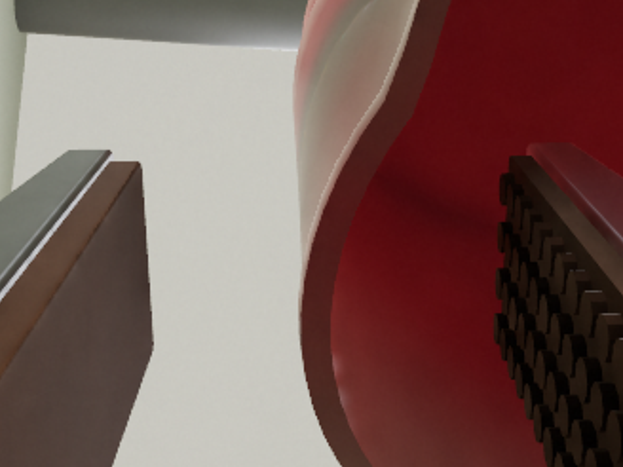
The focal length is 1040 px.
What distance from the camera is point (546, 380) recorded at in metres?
0.082

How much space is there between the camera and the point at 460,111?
17.4 centimetres

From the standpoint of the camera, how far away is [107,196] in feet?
0.289

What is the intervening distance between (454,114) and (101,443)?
0.109m

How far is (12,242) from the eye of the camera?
7.3 cm

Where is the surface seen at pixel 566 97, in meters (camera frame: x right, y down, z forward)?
(0.042, -0.023, 0.173)

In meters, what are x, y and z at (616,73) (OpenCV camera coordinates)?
(0.050, -0.026, 0.170)

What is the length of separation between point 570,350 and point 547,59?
0.342 ft

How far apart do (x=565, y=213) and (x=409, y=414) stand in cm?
6.1

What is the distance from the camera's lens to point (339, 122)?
10.7cm

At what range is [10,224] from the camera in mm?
77

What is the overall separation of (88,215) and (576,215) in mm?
38

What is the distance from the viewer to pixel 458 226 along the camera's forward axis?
0.184 meters

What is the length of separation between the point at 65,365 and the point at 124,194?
0.025m

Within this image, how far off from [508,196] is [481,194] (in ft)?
0.289

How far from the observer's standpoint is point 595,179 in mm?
88

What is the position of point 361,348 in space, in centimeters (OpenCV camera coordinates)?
(0.7, 1.5, 13.4)

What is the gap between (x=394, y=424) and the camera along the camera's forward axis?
5.15 inches
